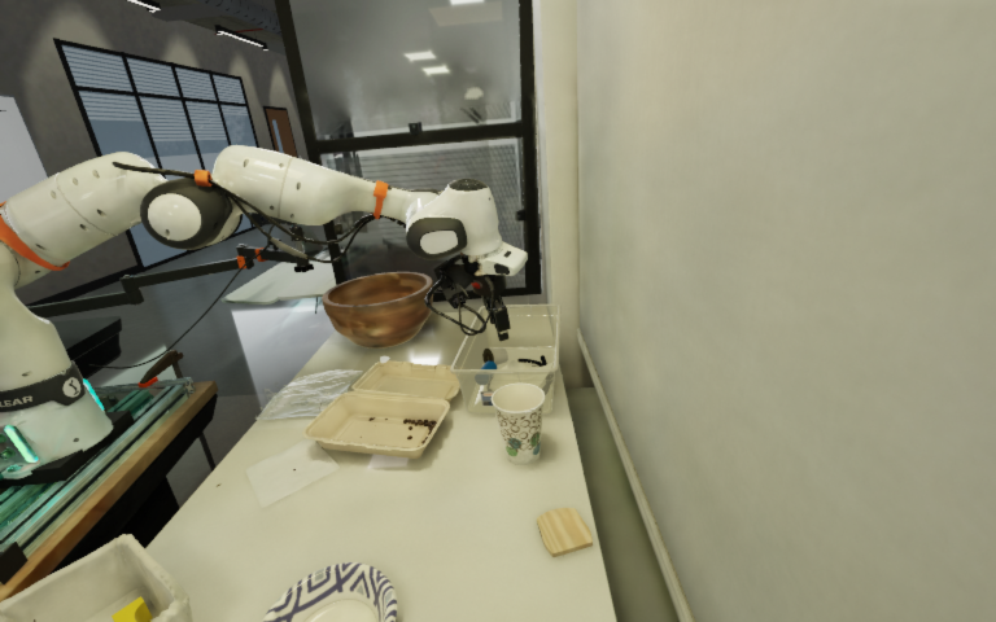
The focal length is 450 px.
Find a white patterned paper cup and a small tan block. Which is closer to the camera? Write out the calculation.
White patterned paper cup: pixel (515, 425), depth ~ 71.9 cm
Small tan block: pixel (571, 535), depth ~ 60.9 cm
Depths: 60.9 < 71.9
Closer: small tan block
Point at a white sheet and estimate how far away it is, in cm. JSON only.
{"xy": [295, 460], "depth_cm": 81.6}
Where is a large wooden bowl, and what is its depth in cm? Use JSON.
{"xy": [389, 318], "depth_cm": 114.8}
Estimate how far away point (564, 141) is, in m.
1.071
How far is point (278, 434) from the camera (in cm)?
89.9
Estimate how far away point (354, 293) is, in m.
1.356
